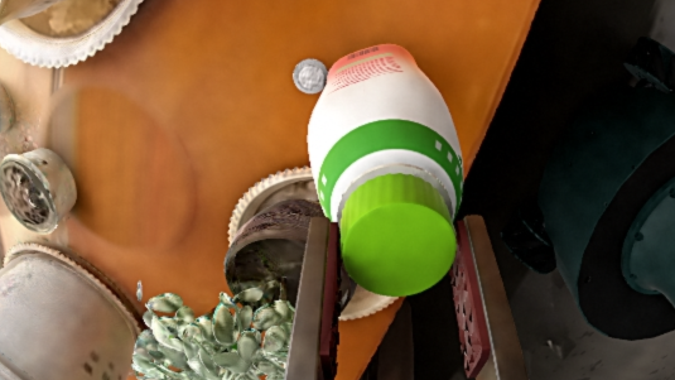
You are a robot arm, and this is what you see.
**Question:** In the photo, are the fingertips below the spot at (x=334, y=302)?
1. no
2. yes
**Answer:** 1.

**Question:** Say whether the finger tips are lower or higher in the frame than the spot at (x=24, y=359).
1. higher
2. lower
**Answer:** 1.

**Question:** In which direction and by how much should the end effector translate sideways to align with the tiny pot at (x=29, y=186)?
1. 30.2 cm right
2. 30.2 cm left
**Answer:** 2.

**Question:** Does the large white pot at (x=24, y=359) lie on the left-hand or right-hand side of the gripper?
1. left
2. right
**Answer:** 1.

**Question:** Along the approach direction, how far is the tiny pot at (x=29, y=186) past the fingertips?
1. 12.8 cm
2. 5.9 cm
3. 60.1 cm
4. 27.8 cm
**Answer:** 1.

